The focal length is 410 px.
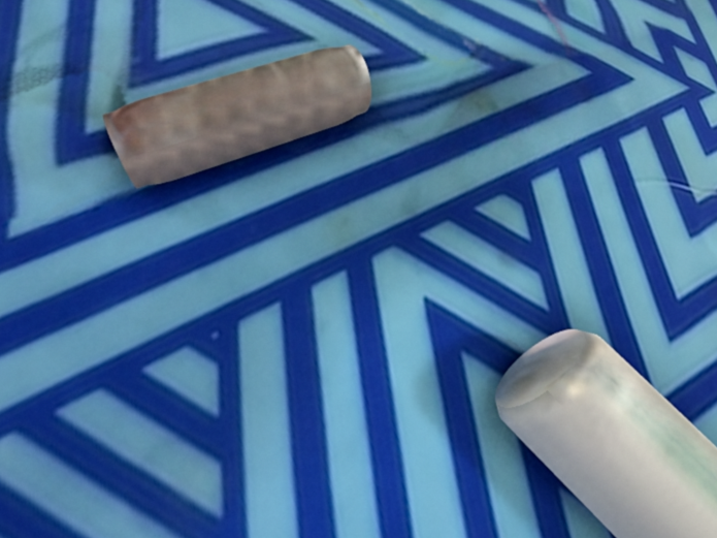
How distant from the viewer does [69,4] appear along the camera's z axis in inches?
4.21

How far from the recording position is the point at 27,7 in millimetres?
104

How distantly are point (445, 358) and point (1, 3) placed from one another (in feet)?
0.495

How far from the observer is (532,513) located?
0.096 meters

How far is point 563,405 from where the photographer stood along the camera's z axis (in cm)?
7.8

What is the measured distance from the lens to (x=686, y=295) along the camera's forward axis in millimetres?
121

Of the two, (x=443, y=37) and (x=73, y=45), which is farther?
(x=443, y=37)

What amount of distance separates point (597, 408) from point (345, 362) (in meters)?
0.049

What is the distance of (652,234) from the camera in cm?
12.5

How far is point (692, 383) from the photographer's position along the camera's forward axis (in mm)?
113

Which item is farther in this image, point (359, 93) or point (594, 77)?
point (594, 77)

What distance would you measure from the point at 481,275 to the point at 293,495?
0.223 feet

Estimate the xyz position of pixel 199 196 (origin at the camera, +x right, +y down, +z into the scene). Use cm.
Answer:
(-4.0, -1.8, 10.0)

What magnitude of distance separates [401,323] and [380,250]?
0.063 ft

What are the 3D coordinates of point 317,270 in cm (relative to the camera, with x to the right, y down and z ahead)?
(-1.1, 0.0, 10.1)

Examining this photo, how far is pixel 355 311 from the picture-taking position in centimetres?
10.0

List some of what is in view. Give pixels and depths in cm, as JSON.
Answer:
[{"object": "pinkish-beige thread spool", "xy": [215, 126], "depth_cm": 8.7}]

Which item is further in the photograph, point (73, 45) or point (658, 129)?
point (658, 129)
